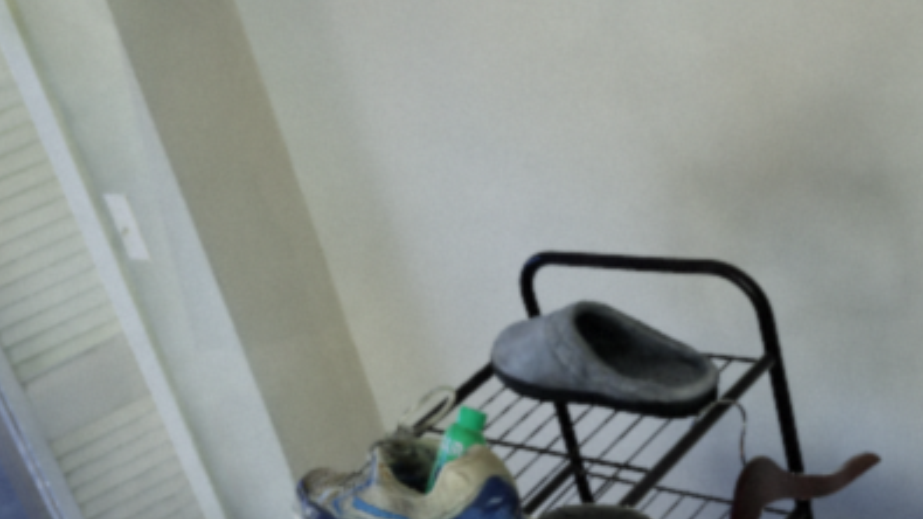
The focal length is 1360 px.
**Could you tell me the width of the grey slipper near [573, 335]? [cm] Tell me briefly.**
Around 9 centimeters, I'd say.

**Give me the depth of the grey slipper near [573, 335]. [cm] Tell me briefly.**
127 centimeters or so.

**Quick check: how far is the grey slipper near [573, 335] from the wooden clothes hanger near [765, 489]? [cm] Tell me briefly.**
Somewhere around 23 centimeters.

